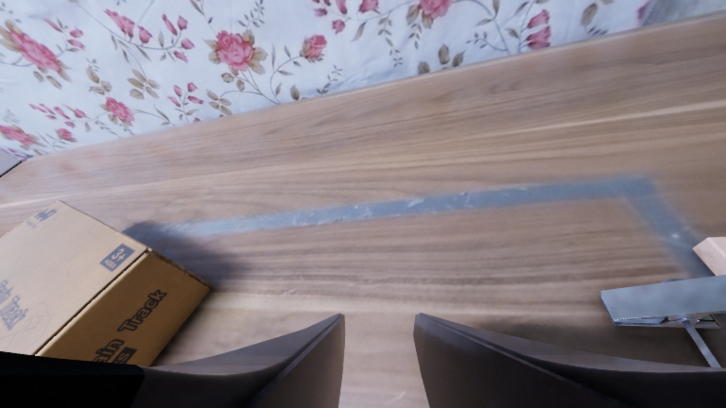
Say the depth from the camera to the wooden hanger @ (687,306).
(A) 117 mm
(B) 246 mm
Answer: A
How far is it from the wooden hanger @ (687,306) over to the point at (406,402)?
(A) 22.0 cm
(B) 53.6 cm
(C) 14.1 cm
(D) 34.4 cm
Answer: C
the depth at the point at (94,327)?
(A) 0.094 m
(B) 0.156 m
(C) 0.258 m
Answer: B
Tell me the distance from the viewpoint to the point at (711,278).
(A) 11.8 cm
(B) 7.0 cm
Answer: A
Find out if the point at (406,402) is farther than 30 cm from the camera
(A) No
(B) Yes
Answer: A
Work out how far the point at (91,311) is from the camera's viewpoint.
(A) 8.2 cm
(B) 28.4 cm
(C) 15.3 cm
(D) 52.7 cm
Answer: C
